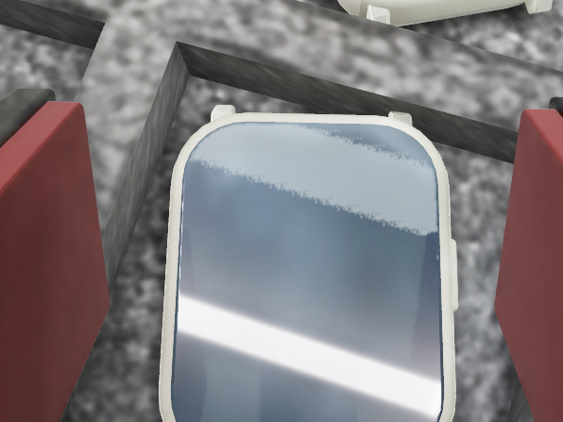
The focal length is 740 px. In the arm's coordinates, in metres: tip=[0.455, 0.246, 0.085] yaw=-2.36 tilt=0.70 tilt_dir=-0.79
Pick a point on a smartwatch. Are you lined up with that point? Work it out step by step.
Smartwatch: pixel (355, 317)
Where the gripper would land if it went straight down: (306, 249)
Offset right in the picture ≈ 0.006 m
Offset up in the picture ≈ -0.009 m
Picture right, in the arm's axes = (cos(yaw), sin(yaw)) = (cos(-2.36), sin(-2.36)) = (-0.710, -0.704)
Picture up, in the arm's axes = (-sin(yaw), cos(yaw)) = (0.704, -0.710)
Move = offset right · picture right + offset up · picture up = 0.006 · (-0.710, -0.704) + (-0.009) · (0.704, -0.710) = (-0.011, 0.002) m
New position = tip + move = (0.455, 0.246) + (-0.011, 0.002) = (0.444, 0.248) m
Distance to move = √((-0.011)² + 0.002²) = 0.011 m
Lined up (within 0.02 m)? 0.011 < 0.02, so yes
